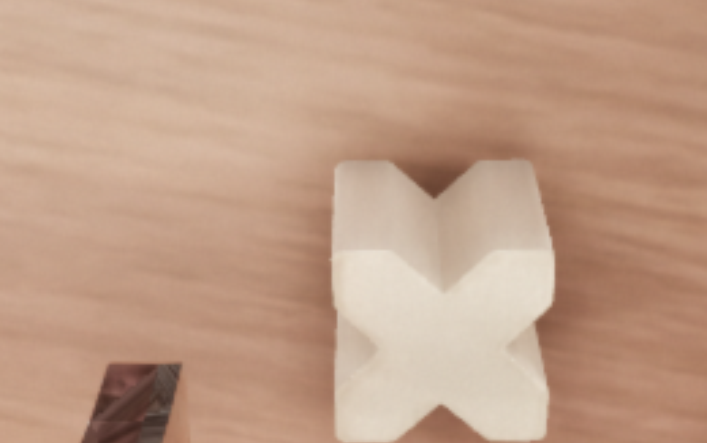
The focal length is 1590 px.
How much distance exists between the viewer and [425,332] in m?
0.170

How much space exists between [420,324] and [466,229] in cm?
1.3

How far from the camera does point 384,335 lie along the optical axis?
0.560 ft

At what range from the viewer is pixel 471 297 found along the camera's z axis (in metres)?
0.169

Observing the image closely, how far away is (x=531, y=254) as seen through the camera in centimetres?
16.6

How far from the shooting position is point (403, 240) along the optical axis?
0.563 feet

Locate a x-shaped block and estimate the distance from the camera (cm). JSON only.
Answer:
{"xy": [430, 305], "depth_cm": 16.9}

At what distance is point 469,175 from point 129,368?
54mm

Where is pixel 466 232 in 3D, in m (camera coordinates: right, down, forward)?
(0.013, 0.001, 0.176)

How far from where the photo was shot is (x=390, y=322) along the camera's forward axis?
0.170m

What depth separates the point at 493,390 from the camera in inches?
6.83

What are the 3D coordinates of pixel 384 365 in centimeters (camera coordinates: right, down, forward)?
(0.3, 1.6, 17.2)

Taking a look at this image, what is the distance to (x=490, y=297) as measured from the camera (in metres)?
0.169

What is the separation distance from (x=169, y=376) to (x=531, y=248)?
0.137ft
